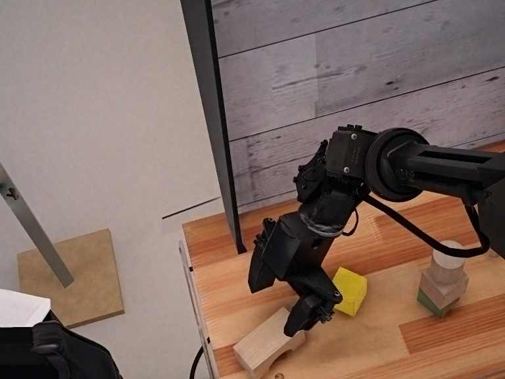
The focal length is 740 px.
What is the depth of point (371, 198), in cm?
50.5
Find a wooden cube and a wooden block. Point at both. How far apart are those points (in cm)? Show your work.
Wooden cube: at (440, 297), depth ≈ 64.8 cm
Wooden block: at (250, 347), depth ≈ 66.1 cm
Difference across the image ≈ 17.3 cm
Depth difference = 66.1 - 64.8 = 1.3 cm
Distance = √(difference across the image² + depth difference²) = √(17.3² + 1.3²) = 17.3 cm
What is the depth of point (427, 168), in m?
0.420
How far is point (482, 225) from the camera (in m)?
0.306
